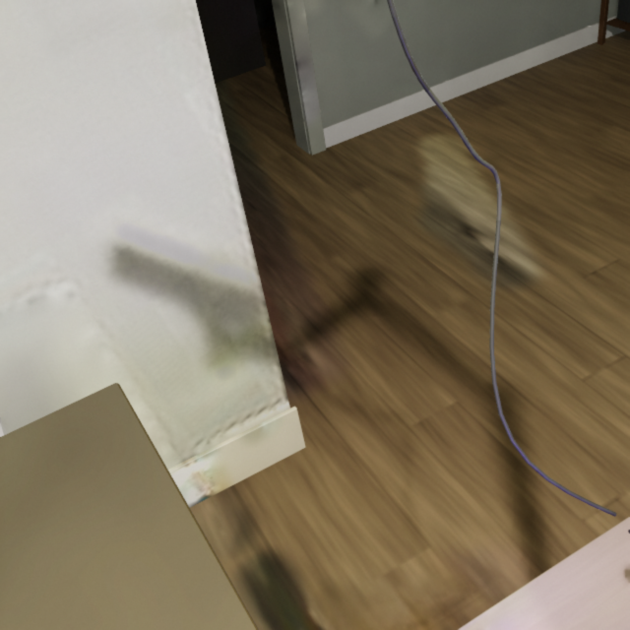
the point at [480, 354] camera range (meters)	2.15
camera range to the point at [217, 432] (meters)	1.82
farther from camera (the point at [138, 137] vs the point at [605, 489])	point at [605, 489]
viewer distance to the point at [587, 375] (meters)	2.03
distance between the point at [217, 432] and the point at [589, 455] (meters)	0.88
